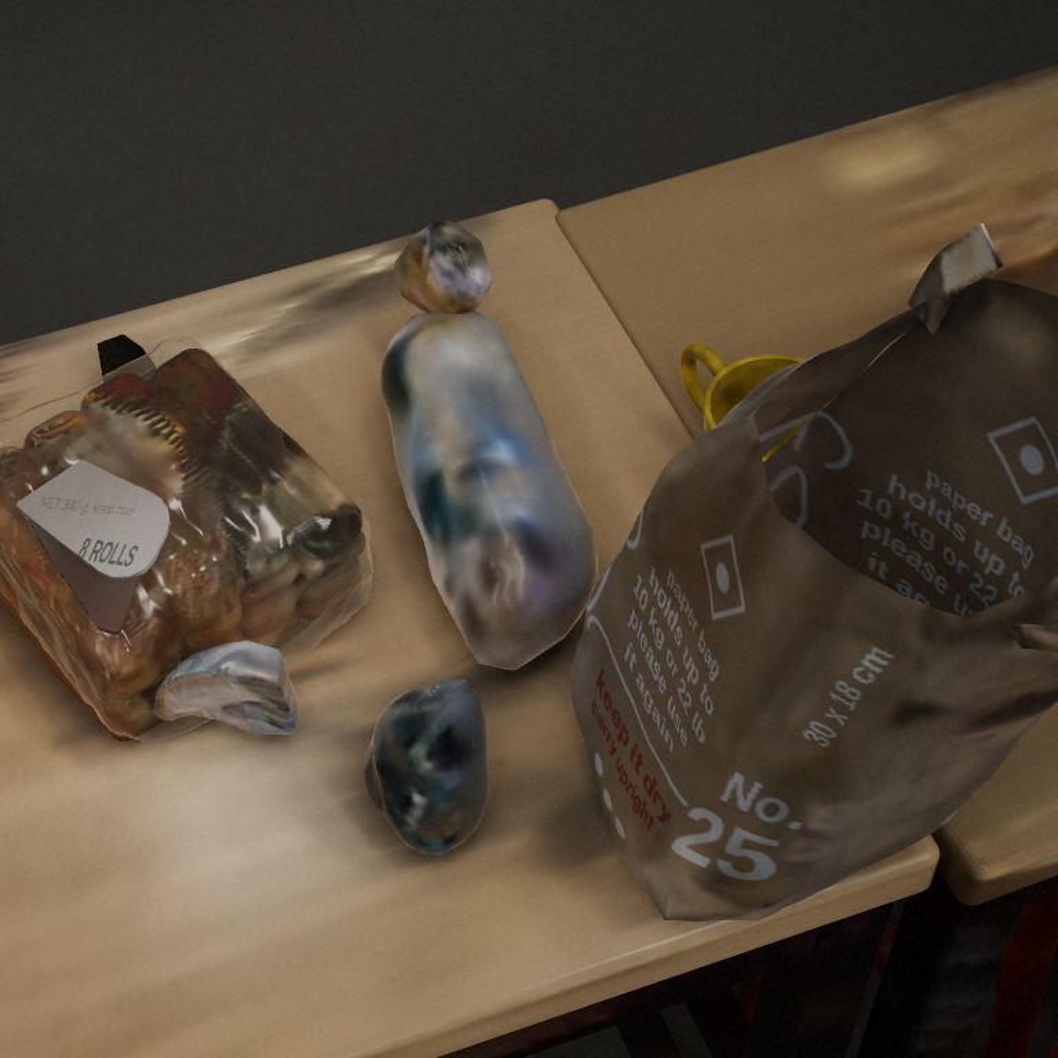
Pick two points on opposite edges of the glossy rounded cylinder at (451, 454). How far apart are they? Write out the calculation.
Actual size ≈ 9.9 cm
Endpoints: (399, 475), (543, 419)
Apparent size = √((543 - 399)² + (475 - 419)²) = 155 px
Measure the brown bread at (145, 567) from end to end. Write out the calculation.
Actual size ≈ 20.6 cm
Endpoints: (38, 651), (301, 447)
Apparent size = √((301 - 38)² + (651 - 447)²) = 333 px
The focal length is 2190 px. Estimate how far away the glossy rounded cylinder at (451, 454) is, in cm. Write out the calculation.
Distance from the camera = focal length × actual size / apparent size = 2190 × 9.9 / 155 = 139.9 cm
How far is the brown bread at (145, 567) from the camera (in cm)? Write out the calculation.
Distance from the camera = focal length × actual size / apparent size = 2190 × 20.6 / 333 = 135.5 cm
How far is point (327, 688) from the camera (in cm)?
135.3
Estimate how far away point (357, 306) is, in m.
1.557
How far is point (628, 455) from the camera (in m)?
1.461
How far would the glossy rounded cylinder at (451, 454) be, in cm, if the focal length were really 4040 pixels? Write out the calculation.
Distance from the camera = focal length × actual size / apparent size = 4040 × 9.9 / 155 = 258.0 cm
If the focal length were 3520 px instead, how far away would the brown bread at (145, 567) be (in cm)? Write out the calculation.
Distance from the camera = focal length × actual size / apparent size = 3520 × 20.6 / 333 = 217.8 cm
